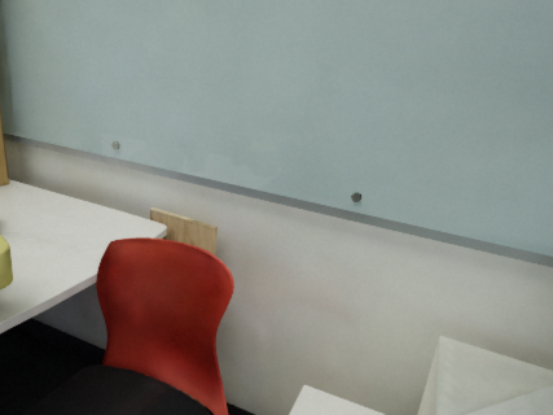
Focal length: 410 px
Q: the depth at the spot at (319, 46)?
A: Approx. 944 mm
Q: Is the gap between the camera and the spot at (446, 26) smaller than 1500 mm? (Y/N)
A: Y
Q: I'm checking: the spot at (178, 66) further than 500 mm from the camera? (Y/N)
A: Y
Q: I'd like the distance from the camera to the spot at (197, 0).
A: Approx. 1029 mm
